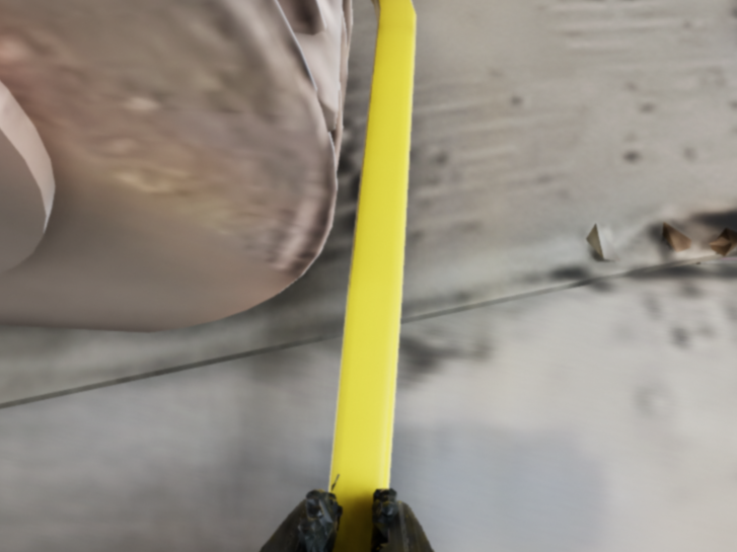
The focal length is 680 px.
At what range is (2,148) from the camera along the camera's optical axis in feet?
0.228

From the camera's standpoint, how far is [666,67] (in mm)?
157

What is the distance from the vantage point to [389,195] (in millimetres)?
115

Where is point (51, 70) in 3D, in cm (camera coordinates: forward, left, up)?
(6.4, 2.9, 1.9)

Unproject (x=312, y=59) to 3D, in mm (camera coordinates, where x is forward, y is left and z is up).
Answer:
(69, 6, 22)

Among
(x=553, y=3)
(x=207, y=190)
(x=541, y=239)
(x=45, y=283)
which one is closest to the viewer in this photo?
(x=207, y=190)

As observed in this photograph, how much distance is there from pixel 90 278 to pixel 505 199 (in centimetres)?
8.0

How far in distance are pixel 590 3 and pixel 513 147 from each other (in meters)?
0.050

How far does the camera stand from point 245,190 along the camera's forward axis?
0.081 m

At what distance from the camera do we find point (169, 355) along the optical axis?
0.126 m

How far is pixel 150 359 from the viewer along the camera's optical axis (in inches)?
4.94

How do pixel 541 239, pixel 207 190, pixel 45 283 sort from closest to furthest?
1. pixel 207 190
2. pixel 45 283
3. pixel 541 239

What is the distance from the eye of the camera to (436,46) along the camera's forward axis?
0.520 ft

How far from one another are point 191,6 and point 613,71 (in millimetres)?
126

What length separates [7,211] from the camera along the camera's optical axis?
0.266 ft

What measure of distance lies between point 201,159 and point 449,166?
3.05 inches

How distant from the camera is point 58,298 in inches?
4.52

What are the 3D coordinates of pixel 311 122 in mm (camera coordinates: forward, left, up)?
(69, 6, 15)

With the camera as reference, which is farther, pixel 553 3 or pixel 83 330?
pixel 553 3

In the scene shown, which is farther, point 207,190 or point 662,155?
point 662,155

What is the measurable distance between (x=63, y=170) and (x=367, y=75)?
89 millimetres

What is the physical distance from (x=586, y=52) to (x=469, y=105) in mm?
33
